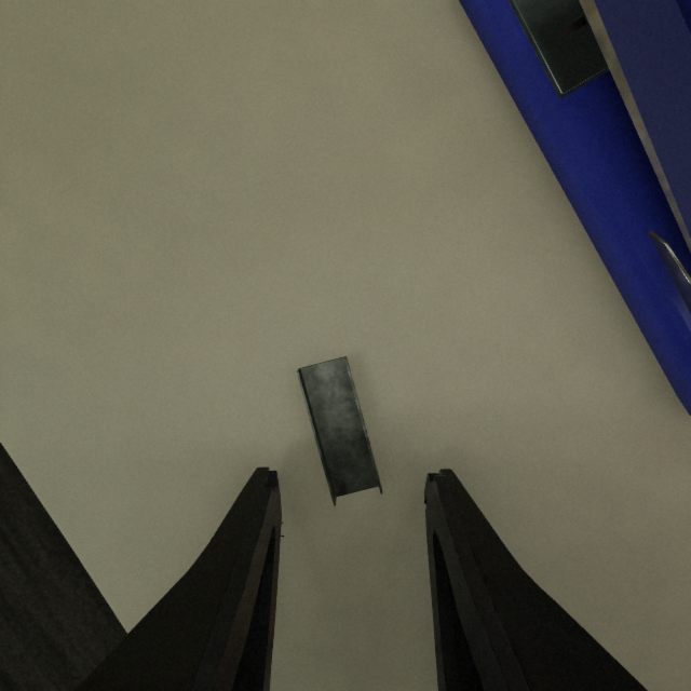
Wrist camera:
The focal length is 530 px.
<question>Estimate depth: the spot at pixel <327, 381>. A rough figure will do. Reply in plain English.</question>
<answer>Looks like 0.13 m.</answer>
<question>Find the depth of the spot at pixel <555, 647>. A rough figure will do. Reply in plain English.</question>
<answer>0.07 m, roughly.</answer>
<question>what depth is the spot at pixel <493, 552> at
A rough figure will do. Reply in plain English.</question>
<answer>Its depth is about 0.09 m.</answer>
